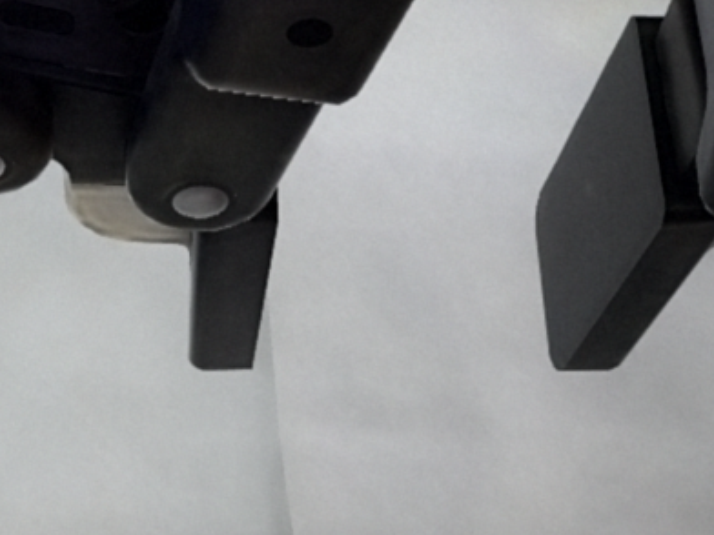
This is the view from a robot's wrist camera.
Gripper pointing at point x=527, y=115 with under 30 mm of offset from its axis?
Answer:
No.
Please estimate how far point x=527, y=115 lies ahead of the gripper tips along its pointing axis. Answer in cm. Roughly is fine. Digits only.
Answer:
6
